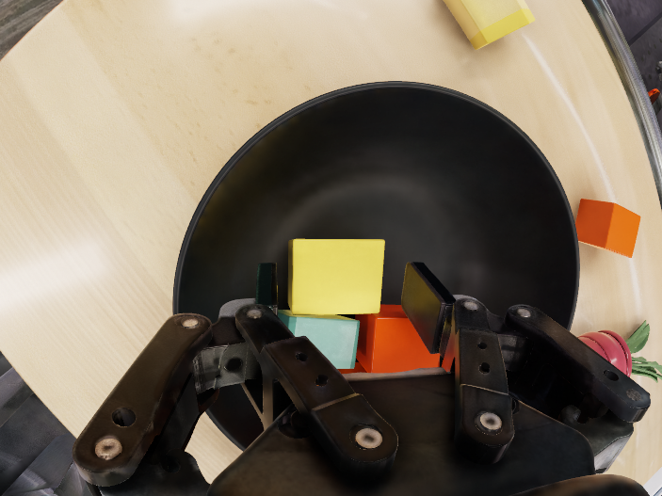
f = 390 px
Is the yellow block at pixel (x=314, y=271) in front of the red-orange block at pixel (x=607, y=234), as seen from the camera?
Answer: Yes
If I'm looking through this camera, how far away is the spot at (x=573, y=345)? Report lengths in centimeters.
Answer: 10.0 centimeters
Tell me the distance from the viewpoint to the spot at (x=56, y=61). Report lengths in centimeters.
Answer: 15.3 centimeters
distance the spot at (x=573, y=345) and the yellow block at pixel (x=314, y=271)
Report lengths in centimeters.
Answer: 10.3 centimeters
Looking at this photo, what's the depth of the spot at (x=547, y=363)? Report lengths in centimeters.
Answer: 10.4 centimeters
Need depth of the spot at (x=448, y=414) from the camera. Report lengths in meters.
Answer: 0.078 meters
